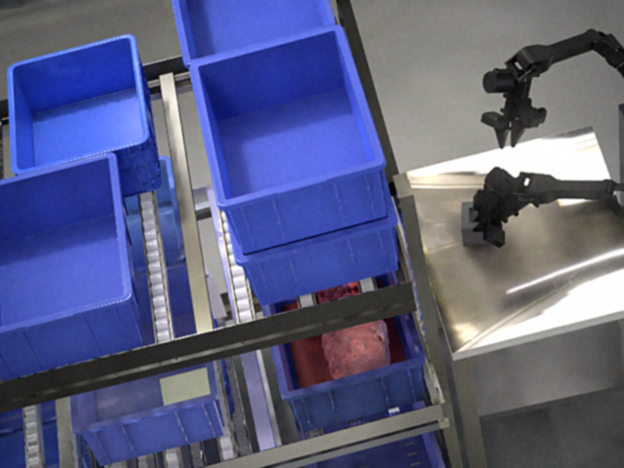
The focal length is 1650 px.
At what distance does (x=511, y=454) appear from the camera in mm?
4945

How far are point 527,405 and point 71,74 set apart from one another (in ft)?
5.161

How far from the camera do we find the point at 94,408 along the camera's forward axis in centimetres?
423.6

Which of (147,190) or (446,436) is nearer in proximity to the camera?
(147,190)

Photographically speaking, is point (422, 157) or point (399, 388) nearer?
point (399, 388)

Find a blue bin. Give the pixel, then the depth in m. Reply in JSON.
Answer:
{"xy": [89, 105], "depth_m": 4.258}

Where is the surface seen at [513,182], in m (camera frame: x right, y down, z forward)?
(0.516, -0.131, 4.234)

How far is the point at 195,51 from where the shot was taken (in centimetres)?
400.5

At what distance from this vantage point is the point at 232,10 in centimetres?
412.2

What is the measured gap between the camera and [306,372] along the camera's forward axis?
4202 mm

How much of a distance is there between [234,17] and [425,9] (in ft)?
6.876

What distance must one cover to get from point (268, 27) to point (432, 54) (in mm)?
1981

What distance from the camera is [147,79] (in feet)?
14.253

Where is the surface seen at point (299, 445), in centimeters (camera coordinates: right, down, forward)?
(-3.0, 51.9, 405.7)

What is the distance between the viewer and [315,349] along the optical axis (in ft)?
13.946

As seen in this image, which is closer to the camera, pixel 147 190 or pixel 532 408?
pixel 147 190

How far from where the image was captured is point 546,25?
19.494ft

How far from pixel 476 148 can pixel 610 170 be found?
46.5cm
